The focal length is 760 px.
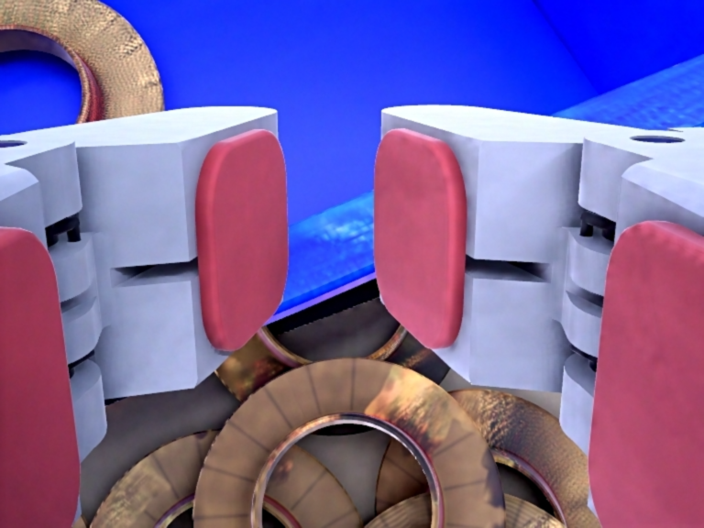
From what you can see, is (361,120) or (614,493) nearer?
(614,493)

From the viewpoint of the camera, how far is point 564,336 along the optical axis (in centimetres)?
10.2

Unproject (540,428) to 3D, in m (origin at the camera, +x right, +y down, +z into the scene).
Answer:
(0.090, 0.079, 0.365)

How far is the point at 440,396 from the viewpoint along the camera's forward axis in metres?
0.342

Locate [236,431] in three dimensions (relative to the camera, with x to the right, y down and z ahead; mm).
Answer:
(-52, 75, 342)

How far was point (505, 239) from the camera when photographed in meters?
0.100

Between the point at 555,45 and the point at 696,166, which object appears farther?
the point at 555,45

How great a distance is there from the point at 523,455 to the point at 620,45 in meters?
0.191

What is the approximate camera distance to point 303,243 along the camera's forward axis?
0.200 meters

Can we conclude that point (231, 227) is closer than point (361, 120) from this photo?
Yes

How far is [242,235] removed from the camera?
0.111 m

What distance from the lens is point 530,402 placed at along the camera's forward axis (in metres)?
0.368

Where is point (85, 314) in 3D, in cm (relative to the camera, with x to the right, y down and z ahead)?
(-3.1, 0.6, 9.0)

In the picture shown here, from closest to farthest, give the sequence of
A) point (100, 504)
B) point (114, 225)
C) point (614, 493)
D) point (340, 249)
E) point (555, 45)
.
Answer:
point (614, 493) → point (114, 225) → point (340, 249) → point (100, 504) → point (555, 45)

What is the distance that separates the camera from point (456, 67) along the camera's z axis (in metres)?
0.371

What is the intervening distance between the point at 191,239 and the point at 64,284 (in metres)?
0.019

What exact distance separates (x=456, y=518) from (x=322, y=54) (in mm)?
224

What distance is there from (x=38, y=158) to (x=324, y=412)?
27.3cm

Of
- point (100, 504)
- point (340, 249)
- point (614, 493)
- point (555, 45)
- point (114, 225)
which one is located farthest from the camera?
point (555, 45)

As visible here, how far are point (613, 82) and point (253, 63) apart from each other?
16.9 cm

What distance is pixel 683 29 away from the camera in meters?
0.292

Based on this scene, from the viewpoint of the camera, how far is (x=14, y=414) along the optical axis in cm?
6.1
